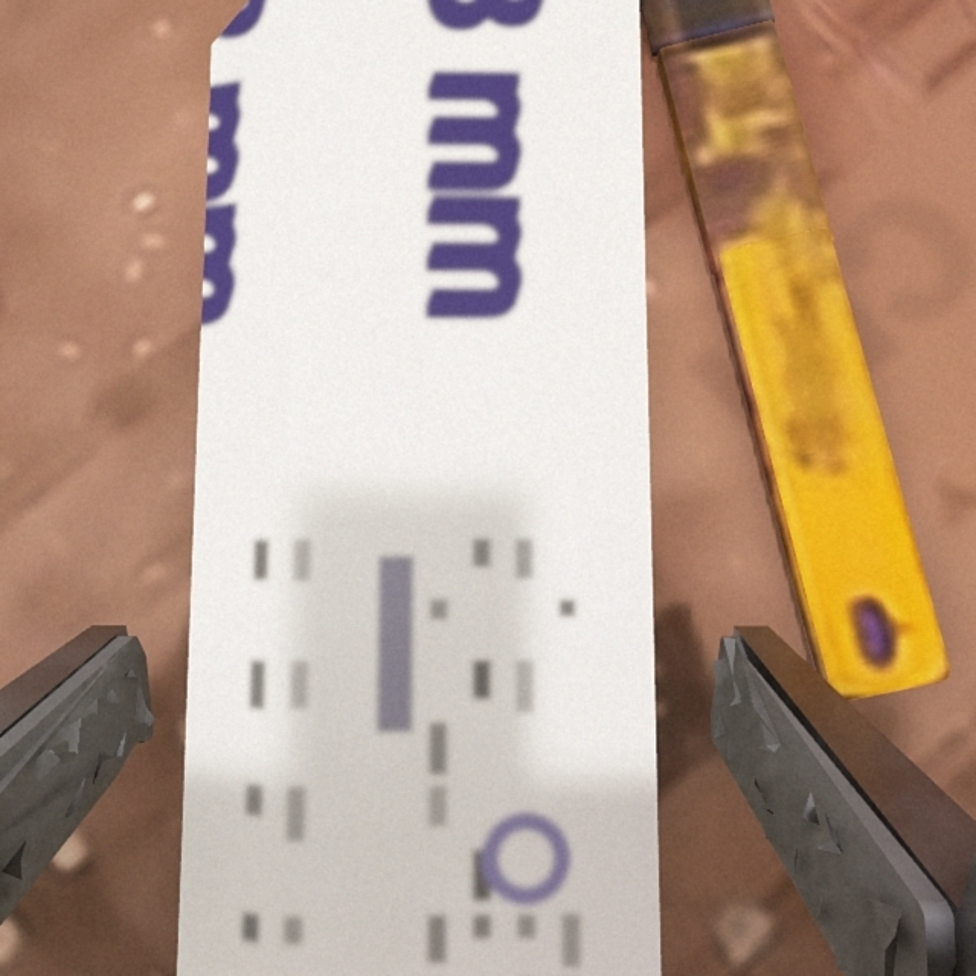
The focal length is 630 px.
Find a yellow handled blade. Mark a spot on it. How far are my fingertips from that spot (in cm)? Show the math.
Where the fingertips would meet: at (431, 685), depth: about 8.1 cm
Yellow handled blade: at (854, 619), depth: about 10.6 cm
Ahead = object depth - fingertip depth = 10.6 - 8.1 = 2.5 cm
Right of the fingertips: about 6.9 cm
Down from the fingertips: about -0.3 cm
Total distance = sqrt(ahead^2 + right^2 + down^2) = sqrt(2.5^2 + 6.9^2 + (-0.3)^2) = 7.3 cm
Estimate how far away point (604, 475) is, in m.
0.07
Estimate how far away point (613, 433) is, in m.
0.07
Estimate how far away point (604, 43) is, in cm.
8.0
